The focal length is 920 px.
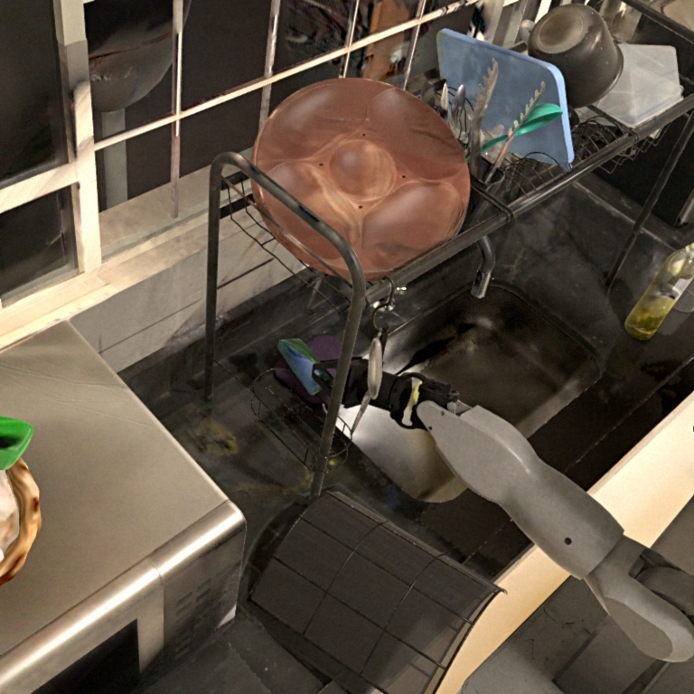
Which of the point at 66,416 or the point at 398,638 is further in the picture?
the point at 398,638

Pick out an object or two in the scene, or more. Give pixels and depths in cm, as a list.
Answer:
- yellow bottle [657, 292]: 172.0 cm
- dish rack [317, 223]: 107.4 cm
- dark gridded panel [344, 547]: 131.9 cm

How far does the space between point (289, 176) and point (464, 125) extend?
0.347 meters

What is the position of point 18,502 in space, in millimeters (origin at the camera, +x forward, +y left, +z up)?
(919, 330, -156)

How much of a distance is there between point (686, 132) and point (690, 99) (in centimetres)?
9.6

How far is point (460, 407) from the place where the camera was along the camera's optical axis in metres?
1.397

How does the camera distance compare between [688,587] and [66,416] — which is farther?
[688,587]

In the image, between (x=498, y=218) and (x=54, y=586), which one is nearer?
(x=54, y=586)

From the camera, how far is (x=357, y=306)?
3.582 feet

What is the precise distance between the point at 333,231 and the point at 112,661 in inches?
21.42

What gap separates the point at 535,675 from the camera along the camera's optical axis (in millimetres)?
1975

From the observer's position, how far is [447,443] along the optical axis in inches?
52.12

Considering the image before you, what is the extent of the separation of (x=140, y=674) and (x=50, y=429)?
12.57 inches

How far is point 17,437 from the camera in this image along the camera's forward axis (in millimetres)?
885

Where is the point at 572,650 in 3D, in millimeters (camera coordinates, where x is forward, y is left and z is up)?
(2028, -500, -672)

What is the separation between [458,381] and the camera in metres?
1.826

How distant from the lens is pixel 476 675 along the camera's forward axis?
6.411ft

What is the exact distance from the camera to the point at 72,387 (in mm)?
1108
